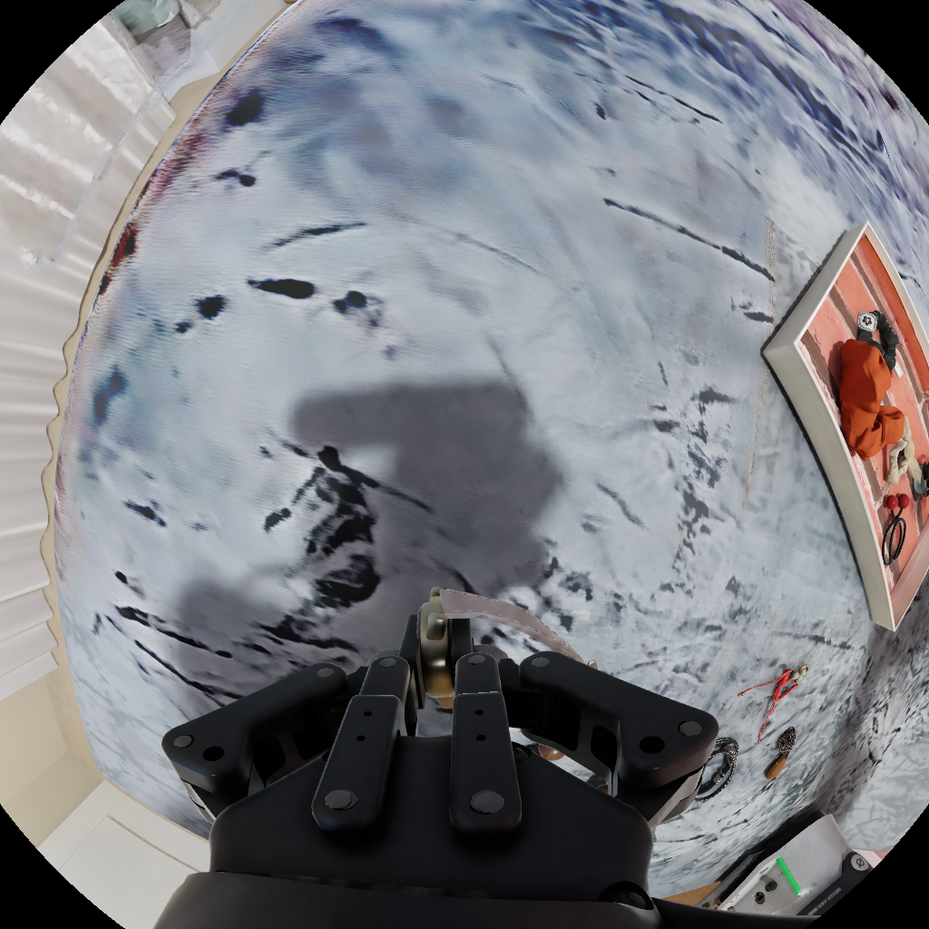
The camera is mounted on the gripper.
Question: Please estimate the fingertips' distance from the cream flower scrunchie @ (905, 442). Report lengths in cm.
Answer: 42.2 centimetres, roughly.

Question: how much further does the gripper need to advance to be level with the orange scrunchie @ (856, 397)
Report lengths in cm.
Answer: About 4.6 centimetres, forward only.

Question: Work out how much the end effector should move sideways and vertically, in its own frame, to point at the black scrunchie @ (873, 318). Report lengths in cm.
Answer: To line the gripper up with the black scrunchie @ (873, 318) in its own frame, it should move 38.7 centimetres right and 20.0 centimetres up.

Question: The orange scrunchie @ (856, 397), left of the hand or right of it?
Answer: Right, I think.

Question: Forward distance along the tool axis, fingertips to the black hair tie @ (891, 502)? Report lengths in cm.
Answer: Around 5.9 centimetres forward.

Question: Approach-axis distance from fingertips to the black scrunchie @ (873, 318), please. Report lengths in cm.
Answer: 6.0 centimetres or so.

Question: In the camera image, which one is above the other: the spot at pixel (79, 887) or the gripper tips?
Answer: In the camera image, the gripper tips are above the spot at pixel (79, 887).

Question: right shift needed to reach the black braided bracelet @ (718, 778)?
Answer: yes

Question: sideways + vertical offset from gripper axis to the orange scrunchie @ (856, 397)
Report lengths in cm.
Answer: It's 31.5 centimetres right and 11.8 centimetres up in the gripper's frame.

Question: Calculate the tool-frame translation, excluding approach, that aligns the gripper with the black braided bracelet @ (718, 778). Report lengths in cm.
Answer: To center the black braided bracelet @ (718, 778) on the tool axis, the gripper moves 24.2 centimetres right and 22.1 centimetres down.

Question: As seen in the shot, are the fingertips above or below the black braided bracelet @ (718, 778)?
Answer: The fingertips appear above the black braided bracelet @ (718, 778) in the shot.

